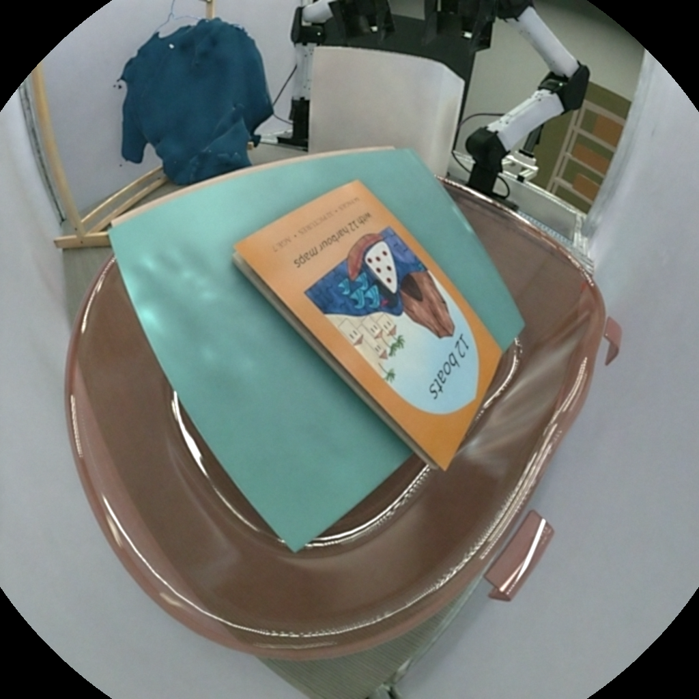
The orange book @ (x=374, y=324) appears at a camera distance of 0.184 m.
As far as I can tell, the wooden clothes rack @ (x=63, y=191) is 0.286 m from the camera.
From the viewpoint of this photo, point (x=306, y=364) is 0.174 m away.
